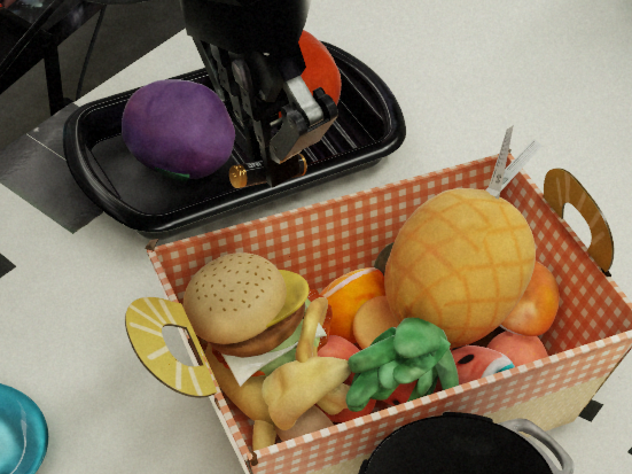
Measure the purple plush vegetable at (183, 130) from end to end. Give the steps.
Physical span ≈ 8.5 cm
Edges: (127, 102), (230, 153)
Apparent span = √((230 − 127)² + (153 − 102)²) = 115 px
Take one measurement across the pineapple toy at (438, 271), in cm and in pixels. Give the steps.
Physical span ≈ 8.4 cm
Edges: (392, 248), (513, 308)
Apparent span = √((513 − 392)² + (308 − 248)²) = 135 px
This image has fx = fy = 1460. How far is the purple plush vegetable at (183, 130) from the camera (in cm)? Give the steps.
Distance from the camera = focal length × physical span / apparent span = 1460 × 8.5 / 115 = 107.9 cm
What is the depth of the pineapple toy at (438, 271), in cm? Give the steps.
Distance from the camera = focal length × physical span / apparent span = 1460 × 8.4 / 135 = 90.8 cm
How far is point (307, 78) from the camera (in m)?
1.086
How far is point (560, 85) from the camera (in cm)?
120.8
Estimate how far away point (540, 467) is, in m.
0.846
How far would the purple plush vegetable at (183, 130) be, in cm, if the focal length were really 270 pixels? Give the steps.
Distance from the camera = focal length × physical span / apparent span = 270 × 8.5 / 115 = 20.0 cm
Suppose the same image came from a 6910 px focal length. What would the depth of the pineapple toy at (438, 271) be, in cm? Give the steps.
Distance from the camera = focal length × physical span / apparent span = 6910 × 8.4 / 135 = 430.0 cm
